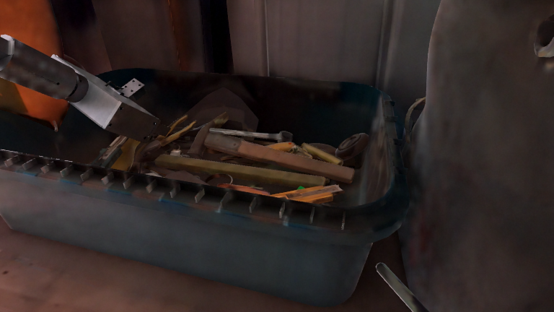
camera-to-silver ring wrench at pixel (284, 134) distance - 0.63 m.
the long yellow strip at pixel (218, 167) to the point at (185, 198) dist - 0.25 m.
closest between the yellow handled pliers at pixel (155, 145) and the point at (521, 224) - The point at (521, 224).
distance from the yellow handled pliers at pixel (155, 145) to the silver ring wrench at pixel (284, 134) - 0.26 m.
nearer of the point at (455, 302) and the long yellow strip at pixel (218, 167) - The point at (455, 302).
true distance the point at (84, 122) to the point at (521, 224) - 0.67 m.
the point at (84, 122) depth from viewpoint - 0.58 m.
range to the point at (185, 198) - 0.27 m.
